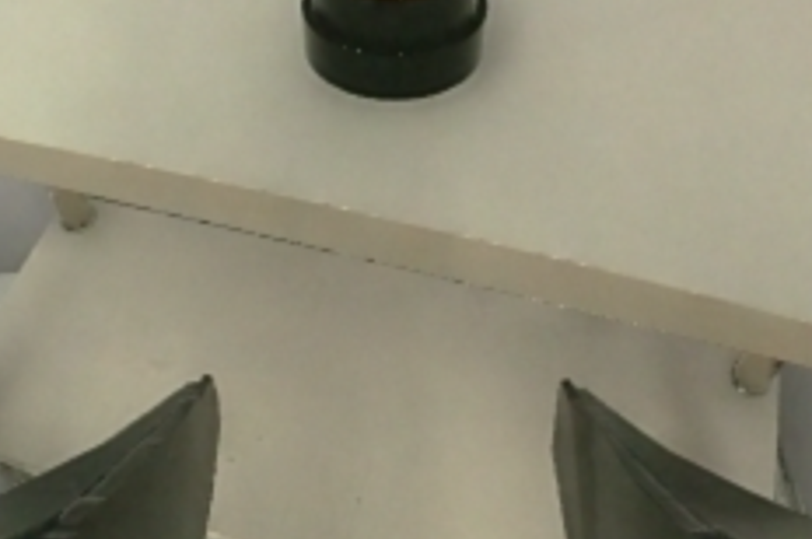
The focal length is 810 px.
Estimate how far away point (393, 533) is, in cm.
41.5
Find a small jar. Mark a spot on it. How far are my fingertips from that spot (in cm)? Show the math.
Where the fingertips would meet: pixel (382, 379), depth ≈ 14.4 cm
Small jar: pixel (421, 19), depth ≈ 17.3 cm
Ahead = object depth − fingertip depth = 17.3 − 14.4 = 2.9 cm
Right of the fingertips ≈ 0.7 cm
Down from the fingertips ≈ -7.7 cm
Total distance = √(ahead² + right² + down²) = √(2.9² + 0.7² + (-7.7)²) = 8.3 cm
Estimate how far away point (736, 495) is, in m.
0.09
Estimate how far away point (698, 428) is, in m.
0.45
